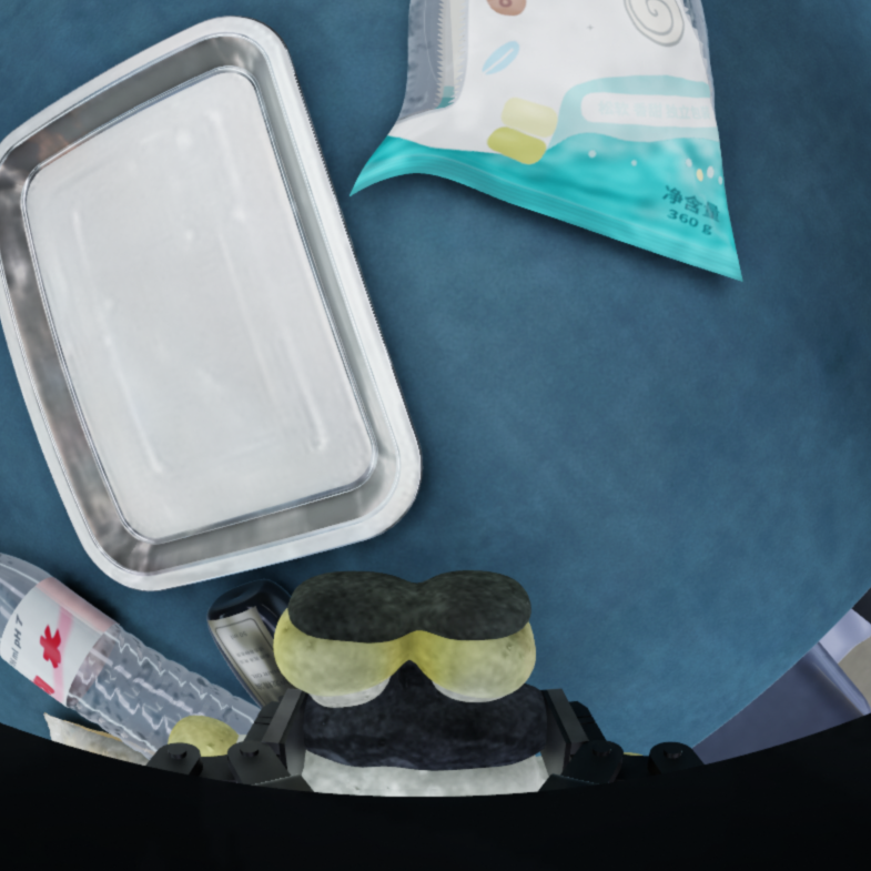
1. To aim the TCP right at the metal tray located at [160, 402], is that up or down in the image?
Up.
2. From the wrist camera, does the clear water bottle located at [8, 605] show up left or right of the gripper?
Left.
3. Do I correct left or right to get aligned with the metal tray?
Left.
4. Tell me whether the jaws would still fall short of the metal tray once pushed 100 mm along their axis. Return a boolean.
False
